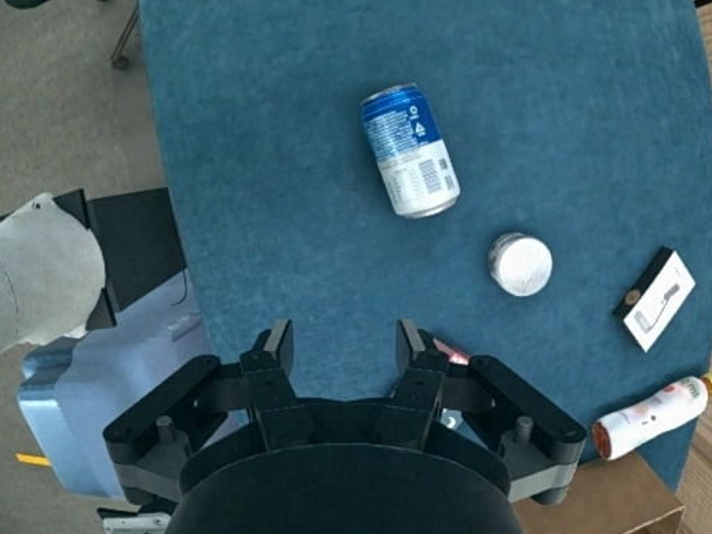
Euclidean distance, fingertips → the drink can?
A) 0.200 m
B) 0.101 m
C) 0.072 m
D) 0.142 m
A

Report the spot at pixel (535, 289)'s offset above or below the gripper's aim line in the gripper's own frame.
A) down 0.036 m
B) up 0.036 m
A

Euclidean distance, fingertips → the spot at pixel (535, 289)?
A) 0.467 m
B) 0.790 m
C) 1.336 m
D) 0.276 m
D

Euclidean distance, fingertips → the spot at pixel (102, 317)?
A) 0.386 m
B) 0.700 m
A

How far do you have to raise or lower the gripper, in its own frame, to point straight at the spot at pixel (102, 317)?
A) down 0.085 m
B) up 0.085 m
A

